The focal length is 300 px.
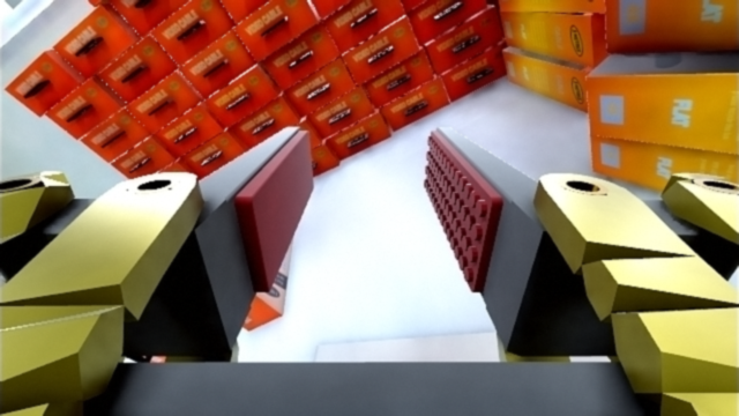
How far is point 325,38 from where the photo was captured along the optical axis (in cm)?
39.5

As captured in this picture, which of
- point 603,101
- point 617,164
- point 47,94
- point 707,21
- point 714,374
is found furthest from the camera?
point 47,94

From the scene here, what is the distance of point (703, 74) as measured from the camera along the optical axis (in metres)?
0.146

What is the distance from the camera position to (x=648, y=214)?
3.4 cm

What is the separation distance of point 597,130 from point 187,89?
47.6 cm

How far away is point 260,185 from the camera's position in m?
0.056

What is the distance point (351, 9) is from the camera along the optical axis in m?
0.379

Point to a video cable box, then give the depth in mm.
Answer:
(51, 72), 392 mm

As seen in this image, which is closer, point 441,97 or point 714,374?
point 714,374

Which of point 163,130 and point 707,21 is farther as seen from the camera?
point 163,130

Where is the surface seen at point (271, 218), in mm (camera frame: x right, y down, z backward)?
(-20, 2, -62)

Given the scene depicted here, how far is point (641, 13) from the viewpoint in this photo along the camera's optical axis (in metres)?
0.165

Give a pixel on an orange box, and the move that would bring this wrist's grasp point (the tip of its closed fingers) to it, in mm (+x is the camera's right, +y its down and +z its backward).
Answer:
(665, 83), offset (160, -50, -55)

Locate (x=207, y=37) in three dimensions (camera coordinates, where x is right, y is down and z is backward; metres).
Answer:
(-0.210, -0.220, -0.384)

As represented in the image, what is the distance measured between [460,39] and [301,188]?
42.2 centimetres

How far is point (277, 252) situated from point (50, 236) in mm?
35

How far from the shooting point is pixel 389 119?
0.477 metres

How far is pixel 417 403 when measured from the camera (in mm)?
20

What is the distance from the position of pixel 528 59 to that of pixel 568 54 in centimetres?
6.4
